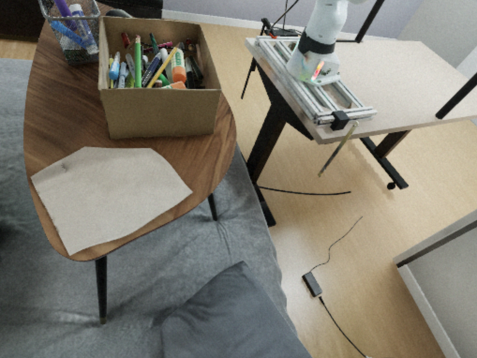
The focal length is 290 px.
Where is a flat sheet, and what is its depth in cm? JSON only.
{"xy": [126, 198], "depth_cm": 46.7}
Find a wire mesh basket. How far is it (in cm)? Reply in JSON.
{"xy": [94, 58], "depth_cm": 65.0}
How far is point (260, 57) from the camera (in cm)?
118.3
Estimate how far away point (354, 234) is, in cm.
171.8
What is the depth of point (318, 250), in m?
1.586
